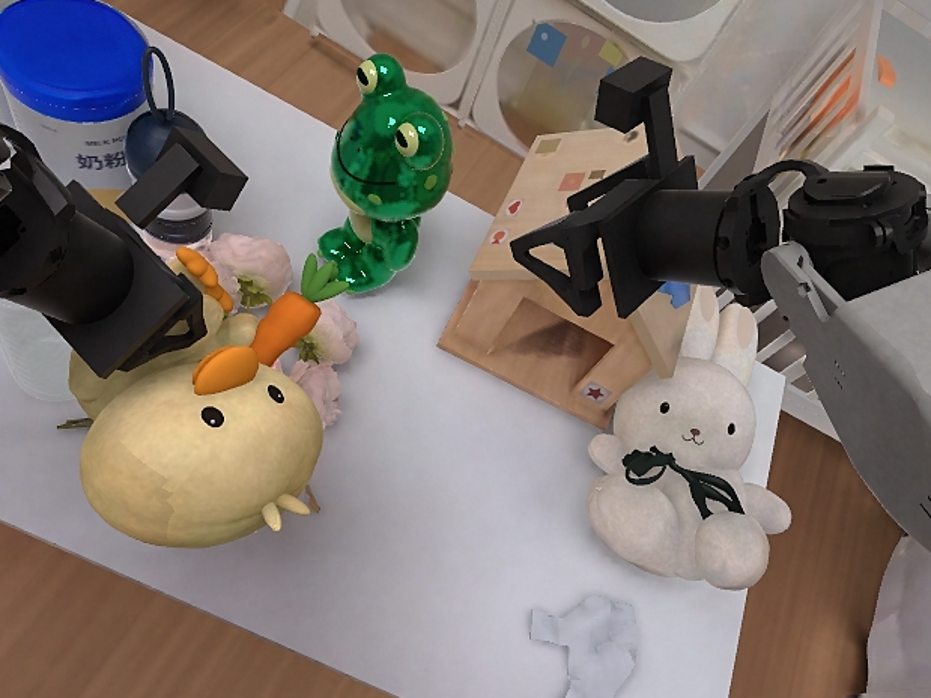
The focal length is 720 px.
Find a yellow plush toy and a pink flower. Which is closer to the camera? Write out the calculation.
Yellow plush toy: at (208, 474), depth ≈ 42.6 cm
Pink flower: at (244, 253), depth ≈ 73.2 cm
Compare the depths: 42.6 < 73.2
Answer: yellow plush toy
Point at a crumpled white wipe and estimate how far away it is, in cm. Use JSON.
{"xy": [594, 652], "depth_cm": 75.8}
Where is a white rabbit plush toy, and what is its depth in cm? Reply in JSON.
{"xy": [674, 432], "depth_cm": 76.9}
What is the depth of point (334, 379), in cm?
72.8
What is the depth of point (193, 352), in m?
0.501
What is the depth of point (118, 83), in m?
0.641
